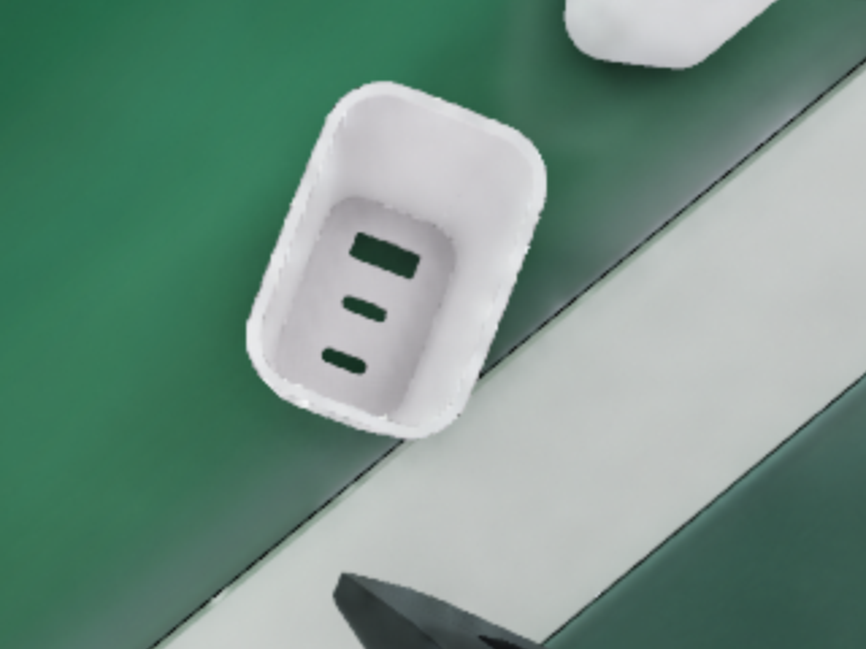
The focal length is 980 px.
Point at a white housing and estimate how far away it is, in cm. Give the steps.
Location: (418, 141)
Endpoints: (335, 418), (456, 105)
Size in the image = sqrt((456 - 335)^2 + (418 - 105)^2) = 336 px
Physical size ≈ 4.3 cm
Depth = focal length * physical size / size in the image = 980 * 4.3 / 336 = 12.5 cm
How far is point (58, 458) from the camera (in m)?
0.18
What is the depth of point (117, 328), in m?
0.18
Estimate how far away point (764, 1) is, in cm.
15.1
